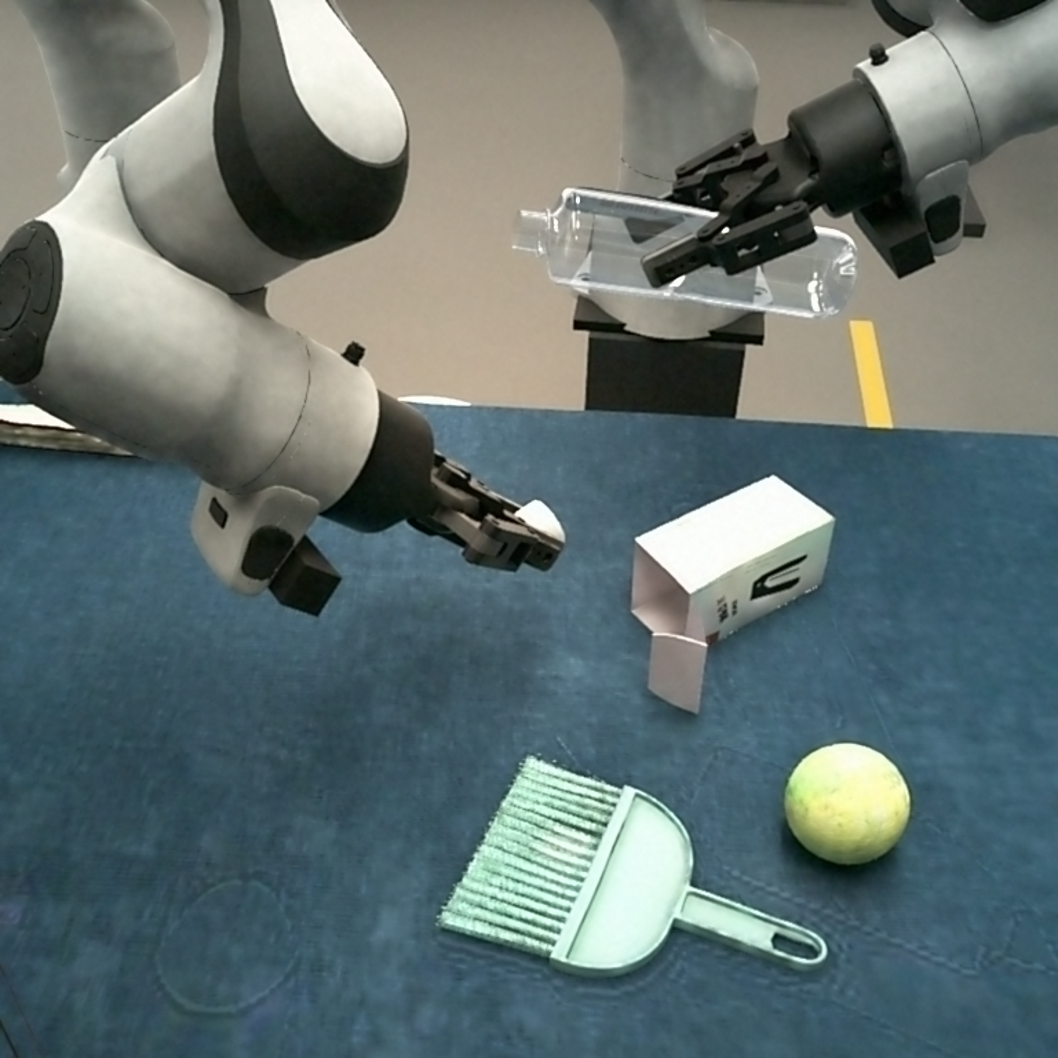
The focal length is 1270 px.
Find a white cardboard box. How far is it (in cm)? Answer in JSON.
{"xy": [701, 571], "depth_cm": 80.1}
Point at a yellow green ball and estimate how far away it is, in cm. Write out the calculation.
Position in the image: (856, 791)
Edges: (785, 803), (908, 803)
Size in the image = 908 - 785 = 123 px
Real size ≈ 6.5 cm
Depth = focal length * real size / size in the image = 1270 * 6.5 / 123 = 67.1 cm
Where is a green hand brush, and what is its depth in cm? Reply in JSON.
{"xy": [612, 874], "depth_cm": 69.3}
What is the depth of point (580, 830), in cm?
71.9
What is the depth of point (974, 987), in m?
0.650
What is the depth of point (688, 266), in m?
0.797
